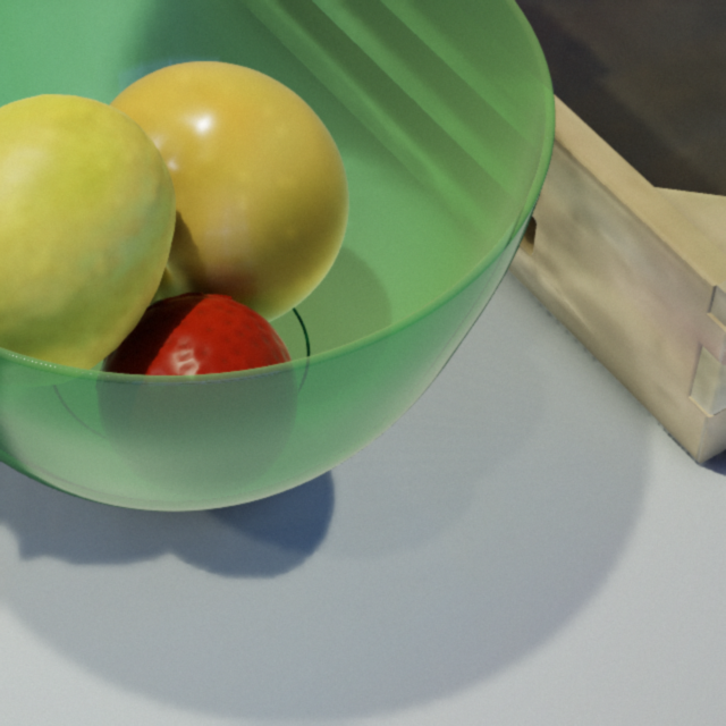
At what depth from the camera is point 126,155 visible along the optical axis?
45.2 centimetres

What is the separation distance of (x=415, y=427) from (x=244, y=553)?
0.171ft

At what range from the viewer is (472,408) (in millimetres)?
516

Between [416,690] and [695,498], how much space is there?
81 millimetres

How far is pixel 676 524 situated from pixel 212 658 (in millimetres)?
107

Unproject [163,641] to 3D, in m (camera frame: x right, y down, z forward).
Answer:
(-0.041, 0.058, 0.471)

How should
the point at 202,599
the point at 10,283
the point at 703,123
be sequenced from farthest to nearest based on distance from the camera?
the point at 703,123
the point at 202,599
the point at 10,283

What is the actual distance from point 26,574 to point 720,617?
0.15 meters

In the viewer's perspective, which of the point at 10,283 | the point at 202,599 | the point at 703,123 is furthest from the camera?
the point at 703,123

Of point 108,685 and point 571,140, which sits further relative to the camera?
point 571,140

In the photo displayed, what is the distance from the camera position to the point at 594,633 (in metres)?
0.48

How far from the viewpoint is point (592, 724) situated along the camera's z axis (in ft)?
1.52

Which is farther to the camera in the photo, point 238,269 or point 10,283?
point 238,269

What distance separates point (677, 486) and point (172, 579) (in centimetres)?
11.4

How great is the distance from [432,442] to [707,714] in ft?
0.29

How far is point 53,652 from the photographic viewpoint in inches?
18.44

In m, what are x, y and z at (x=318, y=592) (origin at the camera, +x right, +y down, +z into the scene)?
(-0.010, 0.049, 0.481)

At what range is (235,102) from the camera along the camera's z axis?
0.49 meters

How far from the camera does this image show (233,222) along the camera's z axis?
19.03 inches

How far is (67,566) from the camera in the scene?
1.584 ft

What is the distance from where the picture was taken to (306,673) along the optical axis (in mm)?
468

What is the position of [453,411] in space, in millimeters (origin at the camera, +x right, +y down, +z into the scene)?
(21, 11, 515)
